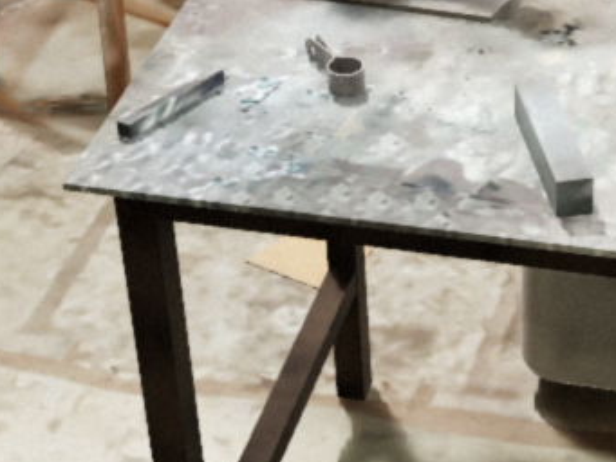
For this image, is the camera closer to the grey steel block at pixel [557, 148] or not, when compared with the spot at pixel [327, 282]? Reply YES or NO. YES
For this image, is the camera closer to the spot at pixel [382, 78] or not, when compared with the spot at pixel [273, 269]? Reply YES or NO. YES
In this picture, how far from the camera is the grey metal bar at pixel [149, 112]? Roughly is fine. around 1.9 meters
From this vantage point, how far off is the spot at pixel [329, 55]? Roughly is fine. around 2.0 meters
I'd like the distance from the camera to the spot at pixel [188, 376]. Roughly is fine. around 2.0 meters
